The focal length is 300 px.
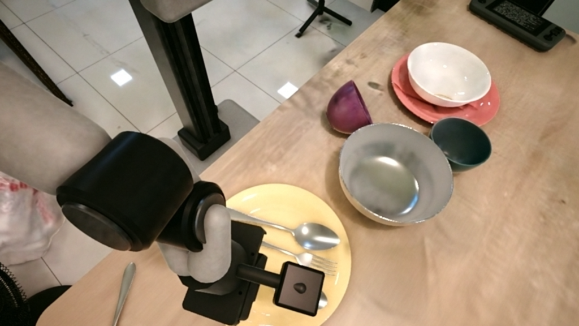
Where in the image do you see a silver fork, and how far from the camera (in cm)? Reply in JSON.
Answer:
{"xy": [301, 258], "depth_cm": 46.1}

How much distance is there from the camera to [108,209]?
16.7 centimetres

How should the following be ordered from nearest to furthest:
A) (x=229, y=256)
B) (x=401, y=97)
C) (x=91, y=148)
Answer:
1. (x=91, y=148)
2. (x=229, y=256)
3. (x=401, y=97)

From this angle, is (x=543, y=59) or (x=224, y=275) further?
(x=543, y=59)

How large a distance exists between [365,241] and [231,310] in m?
0.255

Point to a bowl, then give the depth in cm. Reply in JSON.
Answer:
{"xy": [383, 165], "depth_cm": 54.4}

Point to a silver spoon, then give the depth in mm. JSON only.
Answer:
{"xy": [317, 234], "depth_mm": 479}

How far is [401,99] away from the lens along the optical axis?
0.609 meters

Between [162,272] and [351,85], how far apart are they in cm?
42.3

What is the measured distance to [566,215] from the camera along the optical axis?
0.522 meters

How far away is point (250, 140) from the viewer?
0.574 m

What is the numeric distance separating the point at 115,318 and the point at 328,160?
40.4cm

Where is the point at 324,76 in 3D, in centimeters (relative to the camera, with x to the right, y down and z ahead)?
(7.6, -19.0, 66.5)

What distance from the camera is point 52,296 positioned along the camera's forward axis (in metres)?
1.087

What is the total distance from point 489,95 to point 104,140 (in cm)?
70.3

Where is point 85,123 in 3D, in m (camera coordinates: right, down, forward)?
(-0.129, -0.025, 0.192)

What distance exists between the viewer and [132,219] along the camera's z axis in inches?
6.78

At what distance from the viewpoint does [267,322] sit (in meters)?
0.412

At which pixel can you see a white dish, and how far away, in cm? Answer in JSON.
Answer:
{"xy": [448, 64], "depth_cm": 66.2}

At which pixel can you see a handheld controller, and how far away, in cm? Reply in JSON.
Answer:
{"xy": [544, 41], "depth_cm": 71.3}

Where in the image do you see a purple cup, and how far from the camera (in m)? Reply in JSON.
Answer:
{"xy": [350, 115], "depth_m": 0.520}

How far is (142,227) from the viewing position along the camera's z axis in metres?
0.178

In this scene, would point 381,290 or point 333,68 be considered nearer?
point 381,290
